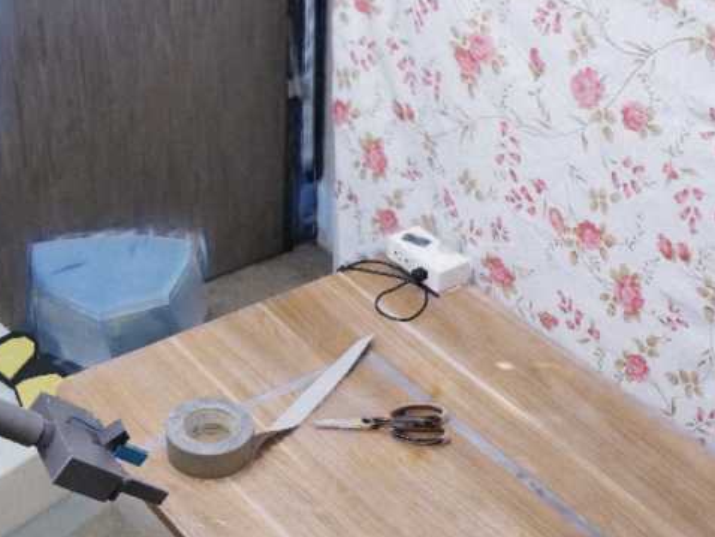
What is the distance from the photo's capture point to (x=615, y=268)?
209.6 centimetres

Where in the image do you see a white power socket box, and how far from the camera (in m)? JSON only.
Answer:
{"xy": [440, 261], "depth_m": 2.362}

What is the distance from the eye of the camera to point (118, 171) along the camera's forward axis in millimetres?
3508

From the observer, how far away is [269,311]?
229.9 cm

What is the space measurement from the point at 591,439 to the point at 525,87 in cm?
54.2

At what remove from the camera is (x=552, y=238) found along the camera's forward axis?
2.18 metres

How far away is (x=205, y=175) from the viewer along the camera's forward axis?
3.70 meters

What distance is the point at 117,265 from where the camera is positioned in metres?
3.19

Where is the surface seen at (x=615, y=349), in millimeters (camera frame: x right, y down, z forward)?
(403, 127, 2154)

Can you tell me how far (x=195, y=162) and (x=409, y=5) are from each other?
1.49 meters

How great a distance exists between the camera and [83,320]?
3.12 m

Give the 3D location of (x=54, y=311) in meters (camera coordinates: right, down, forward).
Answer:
(-0.713, 0.102, 3.180)

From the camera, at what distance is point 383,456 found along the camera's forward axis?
200.7 centimetres

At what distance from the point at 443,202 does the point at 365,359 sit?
35.7 cm

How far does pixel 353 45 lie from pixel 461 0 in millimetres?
317

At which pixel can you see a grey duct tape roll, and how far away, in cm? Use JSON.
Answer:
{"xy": [210, 467], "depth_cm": 193.4}
